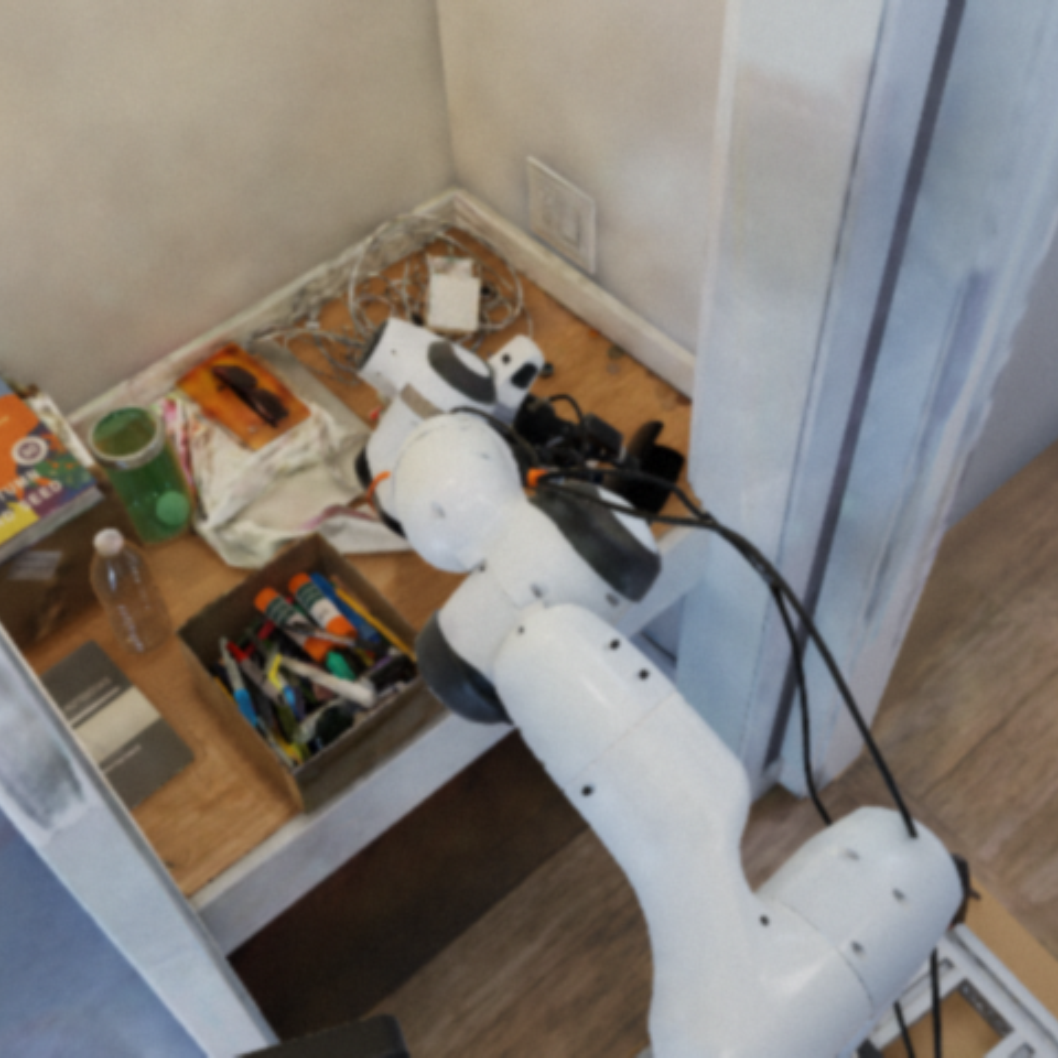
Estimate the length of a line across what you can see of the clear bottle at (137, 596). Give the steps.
Actual span ≈ 6.5 cm
Opposite edges: (103, 610), (158, 588)
Span in the image = √((158 - 103)² + (610 - 588)²) = 59 px
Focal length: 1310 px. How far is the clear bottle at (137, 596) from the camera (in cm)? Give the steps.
Distance from the camera = focal length × actual span / span in the image = 1310 × 6.5 / 59 = 144.3 cm
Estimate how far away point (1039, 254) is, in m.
1.27
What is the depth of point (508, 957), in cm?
202.4
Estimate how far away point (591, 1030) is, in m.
1.95
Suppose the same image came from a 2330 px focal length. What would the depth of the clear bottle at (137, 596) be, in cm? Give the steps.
Distance from the camera = focal length × actual span / span in the image = 2330 × 6.5 / 59 = 256.7 cm
